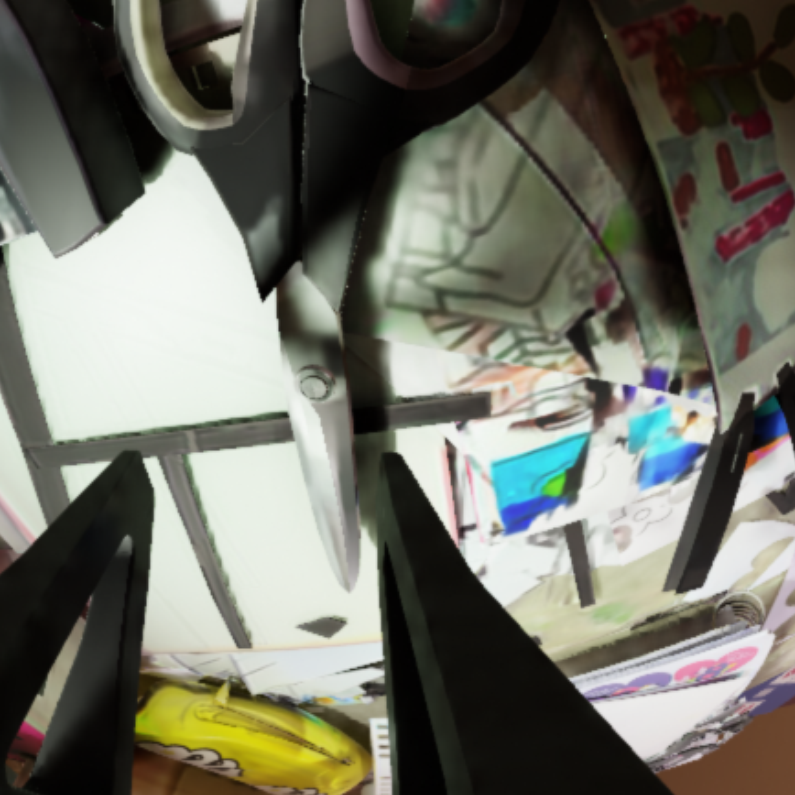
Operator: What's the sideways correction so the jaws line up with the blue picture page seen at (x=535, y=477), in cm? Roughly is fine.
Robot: 8 to the right
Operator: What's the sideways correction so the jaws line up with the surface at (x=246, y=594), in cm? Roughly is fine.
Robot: 2 to the left
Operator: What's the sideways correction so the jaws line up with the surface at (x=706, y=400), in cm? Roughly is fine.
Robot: 12 to the right
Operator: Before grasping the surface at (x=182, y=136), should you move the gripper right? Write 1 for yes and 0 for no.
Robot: 0
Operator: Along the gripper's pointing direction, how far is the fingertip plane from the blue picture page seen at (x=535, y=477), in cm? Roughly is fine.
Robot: 4
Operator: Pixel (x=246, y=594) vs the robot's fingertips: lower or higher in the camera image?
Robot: lower
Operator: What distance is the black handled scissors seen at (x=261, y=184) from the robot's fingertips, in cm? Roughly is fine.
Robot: 5
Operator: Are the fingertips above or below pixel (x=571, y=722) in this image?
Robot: above
